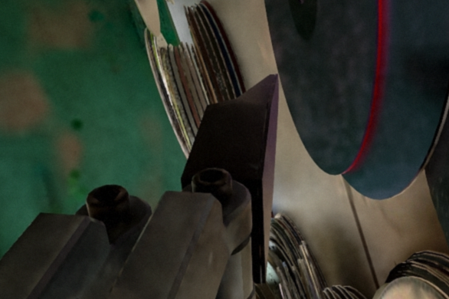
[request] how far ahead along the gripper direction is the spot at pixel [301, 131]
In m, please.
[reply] 0.051
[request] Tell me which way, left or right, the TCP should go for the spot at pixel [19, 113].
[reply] left
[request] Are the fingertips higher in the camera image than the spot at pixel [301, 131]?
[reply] yes
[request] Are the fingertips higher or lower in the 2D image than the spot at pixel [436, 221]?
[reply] higher
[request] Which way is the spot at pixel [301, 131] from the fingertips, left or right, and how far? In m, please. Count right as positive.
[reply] -0.010
